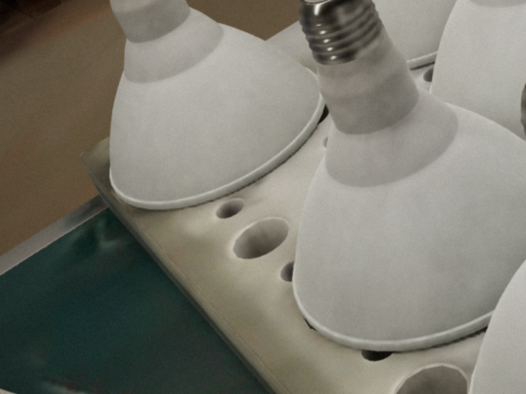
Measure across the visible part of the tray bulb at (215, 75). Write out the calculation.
Physical size ~ 9.5 cm
Opposite edges: (119, 84), (308, 68)
Size in the image = sqrt((308 - 119)**2 + (84 - 68)**2) = 190 px
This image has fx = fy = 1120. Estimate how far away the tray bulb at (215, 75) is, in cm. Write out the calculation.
Depth = focal length * physical size / size in the image = 1120 * 9.5 / 190 = 56.0 cm
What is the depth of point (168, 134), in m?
0.529
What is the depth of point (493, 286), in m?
0.401
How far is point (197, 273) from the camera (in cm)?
49.0
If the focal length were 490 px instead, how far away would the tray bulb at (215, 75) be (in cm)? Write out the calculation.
Depth = focal length * physical size / size in the image = 490 * 9.5 / 190 = 24.5 cm
